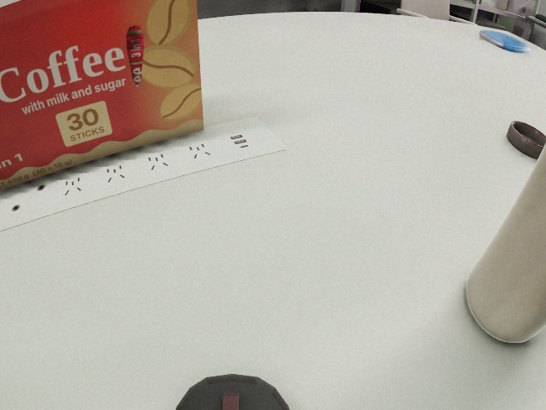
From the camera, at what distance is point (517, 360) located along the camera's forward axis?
178mm

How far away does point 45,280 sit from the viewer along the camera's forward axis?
0.21 m

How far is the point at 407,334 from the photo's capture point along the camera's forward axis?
7.70 inches

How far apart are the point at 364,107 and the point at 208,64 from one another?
257 mm

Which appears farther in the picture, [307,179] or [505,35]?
[505,35]

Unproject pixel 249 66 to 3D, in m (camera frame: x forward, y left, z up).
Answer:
(0.510, 0.033, 0.214)

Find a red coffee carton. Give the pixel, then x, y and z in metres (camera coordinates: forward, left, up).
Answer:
(45, 99), at (0.247, 0.194, 0.094)

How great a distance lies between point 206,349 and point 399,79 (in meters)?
0.50

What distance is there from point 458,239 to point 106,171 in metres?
0.32

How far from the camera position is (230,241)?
0.804 ft

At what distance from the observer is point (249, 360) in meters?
0.18

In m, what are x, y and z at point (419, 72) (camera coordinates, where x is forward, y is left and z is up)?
(0.559, -0.265, 0.237)

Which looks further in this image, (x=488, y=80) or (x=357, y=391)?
(x=488, y=80)

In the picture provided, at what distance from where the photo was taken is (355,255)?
24.2 centimetres

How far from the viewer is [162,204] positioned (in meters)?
0.27

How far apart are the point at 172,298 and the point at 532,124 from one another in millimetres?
589

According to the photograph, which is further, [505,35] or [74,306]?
[505,35]

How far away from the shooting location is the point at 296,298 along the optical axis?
0.21 m
